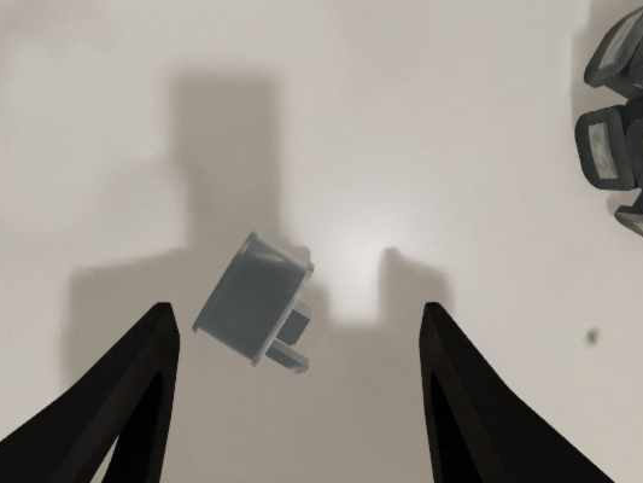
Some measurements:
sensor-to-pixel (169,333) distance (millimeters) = 120
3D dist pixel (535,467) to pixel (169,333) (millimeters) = 79
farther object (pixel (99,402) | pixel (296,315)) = pixel (296,315)
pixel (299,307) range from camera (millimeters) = 149
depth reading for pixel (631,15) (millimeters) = 149
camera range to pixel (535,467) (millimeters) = 73
